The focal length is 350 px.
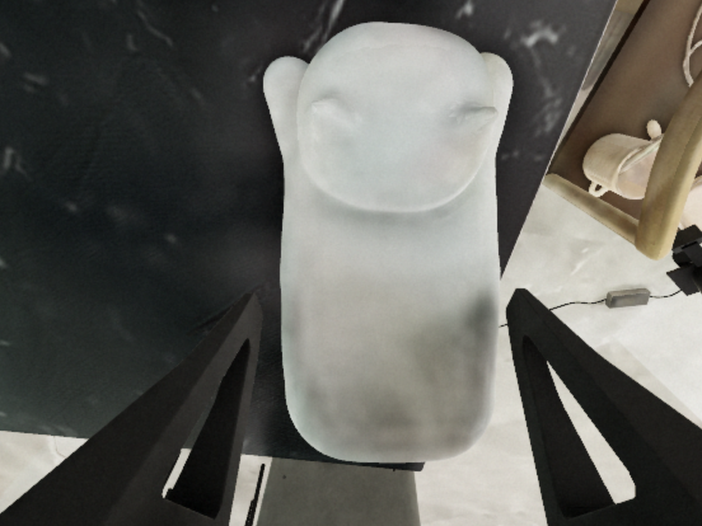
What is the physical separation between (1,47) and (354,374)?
180 mm

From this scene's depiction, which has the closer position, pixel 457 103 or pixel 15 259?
pixel 457 103

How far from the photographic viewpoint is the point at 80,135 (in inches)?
5.91

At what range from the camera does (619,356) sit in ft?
4.425

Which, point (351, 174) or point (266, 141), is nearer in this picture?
point (351, 174)

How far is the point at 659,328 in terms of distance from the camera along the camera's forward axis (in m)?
1.273

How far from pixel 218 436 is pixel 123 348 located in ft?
0.447

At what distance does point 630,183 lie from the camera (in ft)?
1.761

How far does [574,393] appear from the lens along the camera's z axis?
0.084 metres

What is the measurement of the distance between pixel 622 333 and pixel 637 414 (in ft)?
5.212

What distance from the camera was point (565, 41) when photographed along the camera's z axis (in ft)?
0.406

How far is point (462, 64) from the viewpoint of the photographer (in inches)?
3.50

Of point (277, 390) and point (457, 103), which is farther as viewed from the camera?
point (277, 390)

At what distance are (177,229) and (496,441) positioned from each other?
1855 mm

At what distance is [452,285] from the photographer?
0.121 metres

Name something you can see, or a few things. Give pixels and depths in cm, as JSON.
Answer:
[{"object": "grey power adapter", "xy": [636, 295], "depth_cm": 116.8}, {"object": "white cat figurine", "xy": [427, 250], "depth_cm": 12.1}, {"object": "brown furniture", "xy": [650, 69], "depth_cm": 49.1}]

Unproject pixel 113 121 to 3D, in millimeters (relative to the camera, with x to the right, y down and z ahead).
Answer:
(-98, -60, 147)

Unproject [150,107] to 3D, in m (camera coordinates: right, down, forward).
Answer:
(-0.081, -0.064, 0.143)
